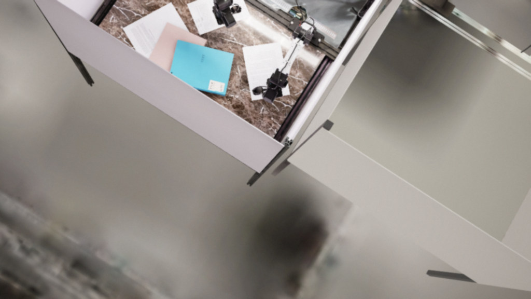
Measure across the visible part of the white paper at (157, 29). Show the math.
True size ~ 29.6 cm
Edges: (132, 45), (179, 16)
Size in pixels = sqrt((179 - 132)**2 + (45 - 16)**2) = 55 px
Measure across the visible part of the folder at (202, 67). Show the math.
True size ~ 30.9 cm
Edges: (172, 60), (229, 75)
Size in pixels = sqrt((229 - 172)**2 + (75 - 60)**2) = 59 px
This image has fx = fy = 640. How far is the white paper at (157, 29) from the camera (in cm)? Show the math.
Distance from the camera = focal length * true size / size in pixels = 640 * 29.6 / 55 = 344.4 cm
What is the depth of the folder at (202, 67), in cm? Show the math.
Distance from the camera = focal length * true size / size in pixels = 640 * 30.9 / 59 = 335.2 cm
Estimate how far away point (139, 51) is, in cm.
337.2
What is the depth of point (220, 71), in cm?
338.5
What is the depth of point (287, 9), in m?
3.491
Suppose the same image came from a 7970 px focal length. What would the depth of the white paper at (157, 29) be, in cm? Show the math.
Distance from the camera = focal length * true size / size in pixels = 7970 * 29.6 / 55 = 4289.3 cm
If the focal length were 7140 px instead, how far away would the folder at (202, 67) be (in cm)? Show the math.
Distance from the camera = focal length * true size / size in pixels = 7140 * 30.9 / 59 = 3739.4 cm
